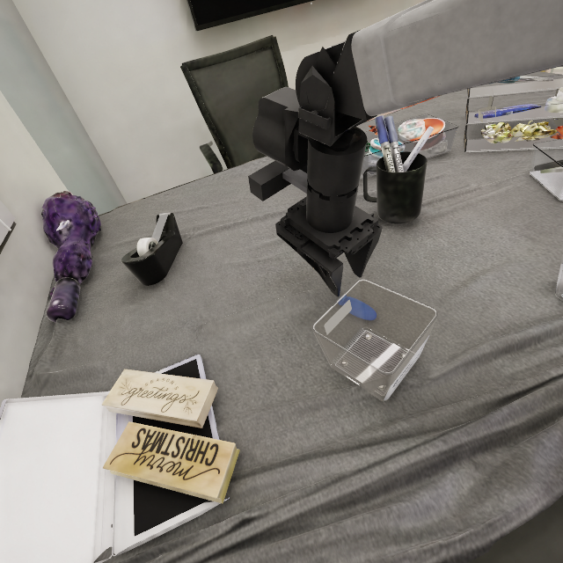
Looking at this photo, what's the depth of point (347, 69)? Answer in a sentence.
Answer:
In camera coordinates, point (347, 69) has a depth of 9.4 inches.
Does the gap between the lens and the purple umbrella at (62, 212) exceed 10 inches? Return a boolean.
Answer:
True
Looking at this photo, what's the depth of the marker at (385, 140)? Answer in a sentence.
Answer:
The camera is separated from the marker at (385, 140) by 22.6 inches.
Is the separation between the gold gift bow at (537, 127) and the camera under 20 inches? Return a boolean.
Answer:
False
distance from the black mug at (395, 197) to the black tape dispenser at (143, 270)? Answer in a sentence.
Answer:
The distance from the black mug at (395, 197) to the black tape dispenser at (143, 270) is 18.1 inches.
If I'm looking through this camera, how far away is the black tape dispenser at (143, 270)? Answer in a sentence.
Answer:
The depth of the black tape dispenser at (143, 270) is 23.0 inches.
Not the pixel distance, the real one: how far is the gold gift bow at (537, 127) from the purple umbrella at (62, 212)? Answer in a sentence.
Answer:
The actual distance between the gold gift bow at (537, 127) and the purple umbrella at (62, 212) is close to 41.5 inches.
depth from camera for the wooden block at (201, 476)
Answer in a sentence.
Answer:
The wooden block at (201, 476) sits 12.6 inches from the camera.
